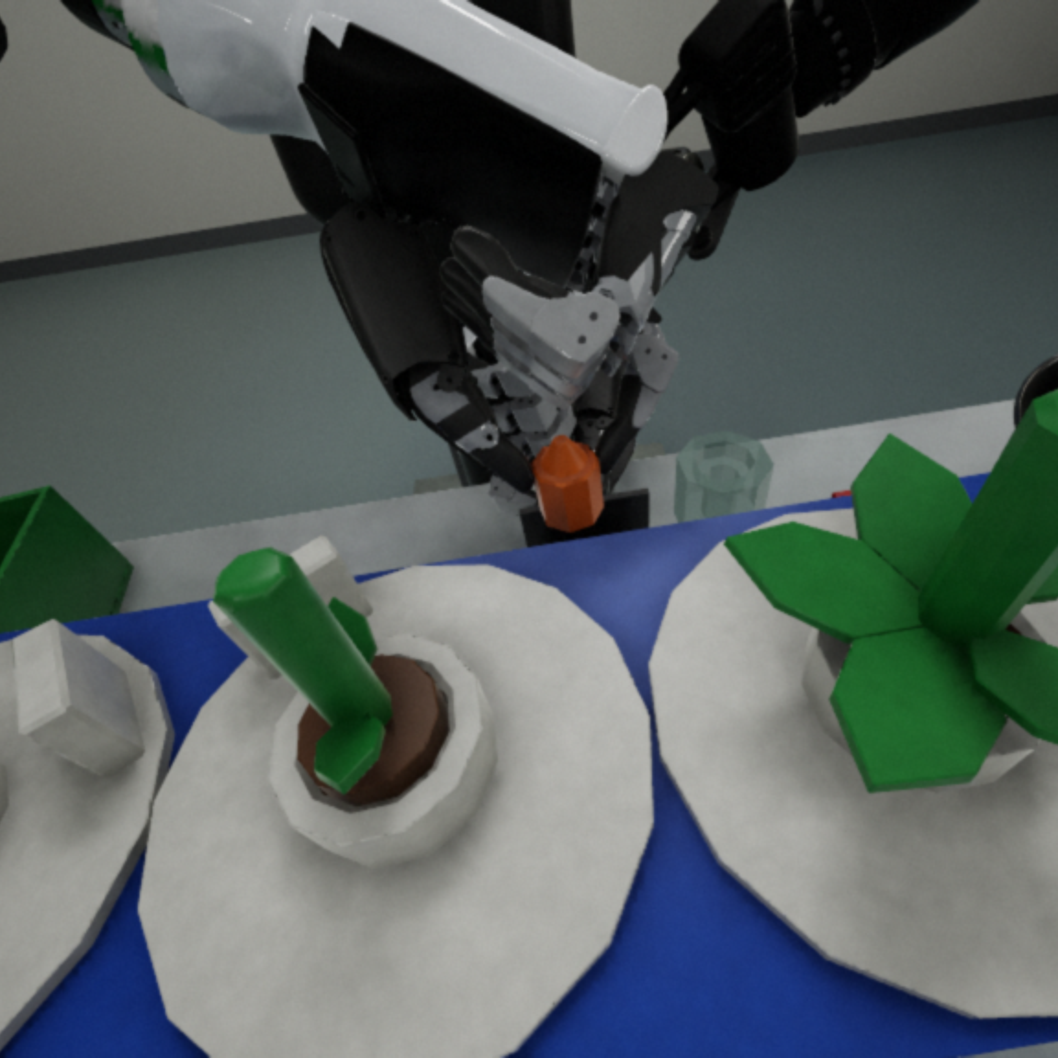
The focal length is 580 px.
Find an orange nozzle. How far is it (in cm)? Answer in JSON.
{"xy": [577, 500], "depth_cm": 20.7}
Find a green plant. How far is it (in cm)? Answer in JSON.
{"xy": [908, 686], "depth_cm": 9.0}
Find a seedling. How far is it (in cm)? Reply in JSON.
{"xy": [360, 702], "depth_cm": 9.7}
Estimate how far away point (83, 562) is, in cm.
32.0
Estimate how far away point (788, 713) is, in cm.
12.0
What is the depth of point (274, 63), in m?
0.145
